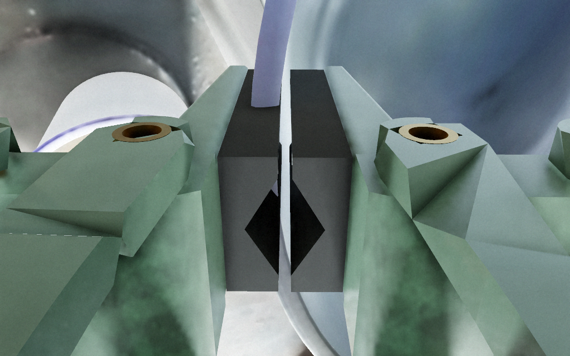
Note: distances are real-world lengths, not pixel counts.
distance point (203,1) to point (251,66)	204 millimeters
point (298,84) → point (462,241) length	63 millimeters
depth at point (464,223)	31 millimeters
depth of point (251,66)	593 millimeters
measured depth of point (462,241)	29 millimeters
